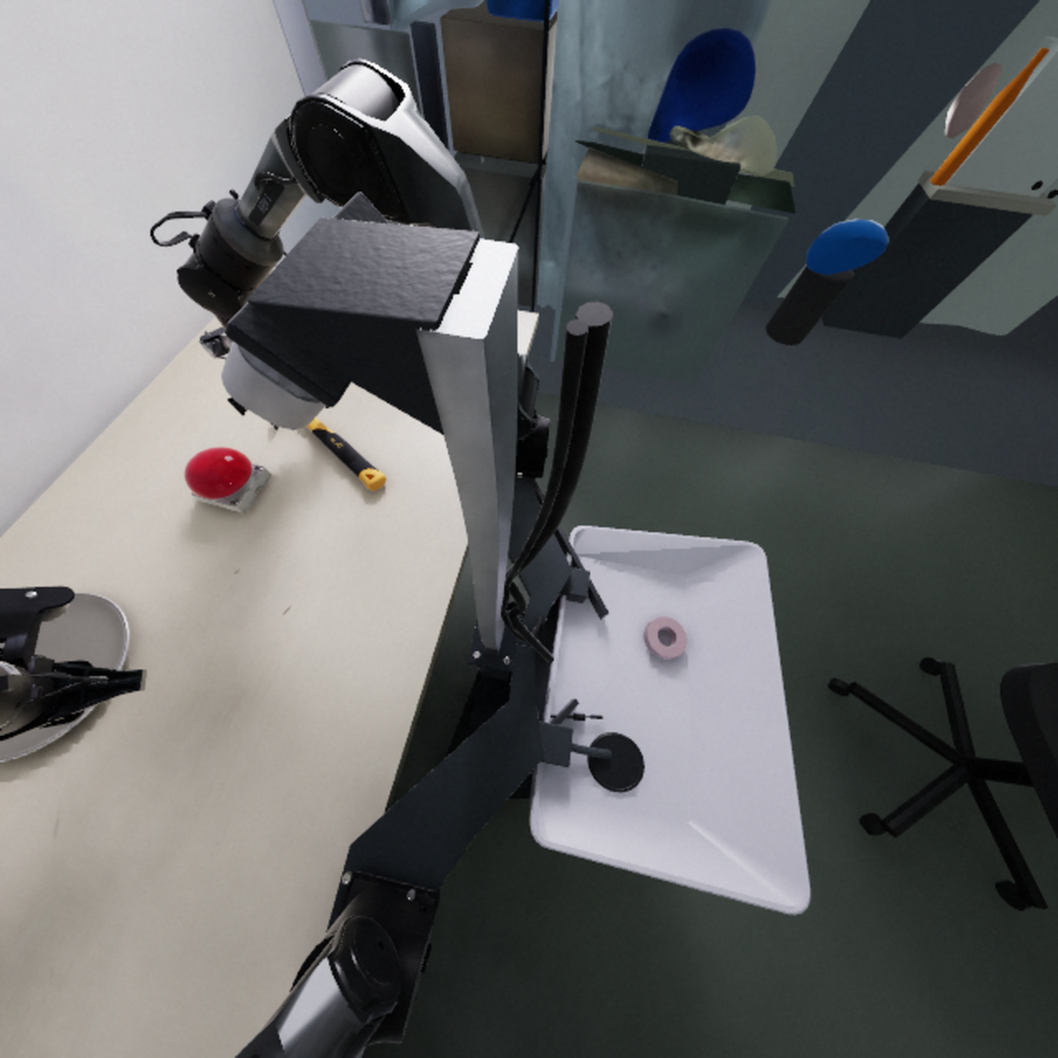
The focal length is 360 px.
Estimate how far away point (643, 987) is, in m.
0.88
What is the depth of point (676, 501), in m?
1.52
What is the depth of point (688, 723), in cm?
49.7
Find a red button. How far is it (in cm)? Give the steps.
Location: (205, 470)
Endpoints: (207, 502), (241, 452)
Apparent size = sqrt((241 - 207)**2 + (502 - 452)**2) = 60 px
Actual size ~ 9.7 cm
Distance = focal length * actual size / apparent size = 360 * 9.7 / 60 = 58.2 cm
